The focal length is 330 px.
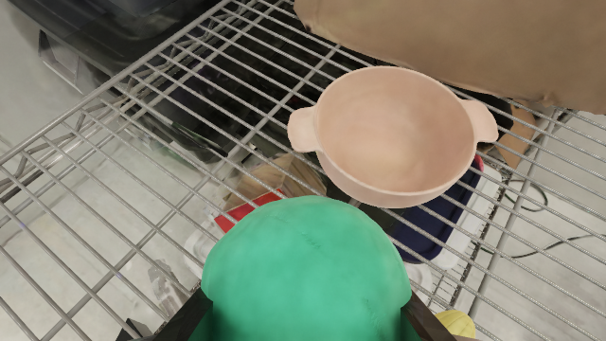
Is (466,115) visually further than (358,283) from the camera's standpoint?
Yes

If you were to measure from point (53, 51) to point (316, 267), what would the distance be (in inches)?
31.24

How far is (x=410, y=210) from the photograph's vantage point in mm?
637

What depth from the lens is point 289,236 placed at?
0.289ft

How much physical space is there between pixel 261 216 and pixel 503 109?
89.2cm

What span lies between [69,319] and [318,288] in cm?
22.9

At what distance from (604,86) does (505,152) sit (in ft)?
1.969

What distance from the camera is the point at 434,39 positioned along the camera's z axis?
320 mm

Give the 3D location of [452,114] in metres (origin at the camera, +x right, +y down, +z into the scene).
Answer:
(0.120, -0.045, 0.263)

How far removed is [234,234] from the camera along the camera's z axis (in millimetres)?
98

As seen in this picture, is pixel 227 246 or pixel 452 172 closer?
pixel 227 246

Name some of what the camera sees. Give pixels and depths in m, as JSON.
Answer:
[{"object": "pink bowl", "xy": [383, 128], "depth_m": 0.302}]

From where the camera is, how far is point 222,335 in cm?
8.5

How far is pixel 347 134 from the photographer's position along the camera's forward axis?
11.68 inches

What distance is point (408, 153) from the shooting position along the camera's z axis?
0.290m

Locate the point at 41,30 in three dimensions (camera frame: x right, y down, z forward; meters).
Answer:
(-0.492, -0.262, 0.612)

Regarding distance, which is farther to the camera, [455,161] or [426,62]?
[426,62]

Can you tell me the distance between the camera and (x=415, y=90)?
0.916ft
